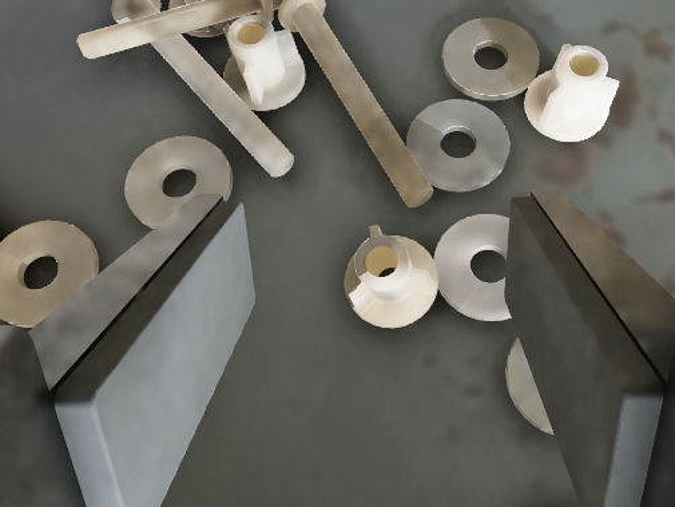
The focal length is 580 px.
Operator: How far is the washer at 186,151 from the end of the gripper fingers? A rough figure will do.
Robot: 0.09 meters
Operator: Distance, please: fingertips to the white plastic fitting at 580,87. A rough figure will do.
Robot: 0.09 meters
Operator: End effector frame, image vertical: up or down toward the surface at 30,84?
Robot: Up
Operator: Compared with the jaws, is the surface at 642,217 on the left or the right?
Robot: Right
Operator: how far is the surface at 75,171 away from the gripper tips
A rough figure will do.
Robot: 0.12 meters
